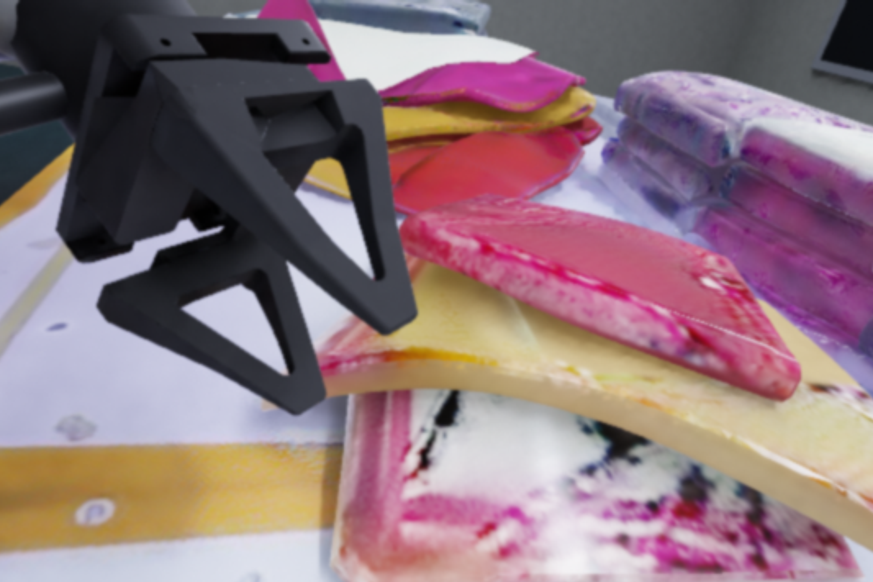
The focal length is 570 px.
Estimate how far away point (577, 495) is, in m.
0.274
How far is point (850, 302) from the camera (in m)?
0.537
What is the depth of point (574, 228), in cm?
35.5
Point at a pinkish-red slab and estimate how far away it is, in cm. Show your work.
Pixel: (606, 274)
Edges: (428, 208), (784, 341)
Apparent size = √((784 - 428)² + (341 - 208)²) = 380 px
True size ≈ 20.8 cm
Depth = focal length × true size / apparent size = 570 × 20.8 / 380 = 31.2 cm
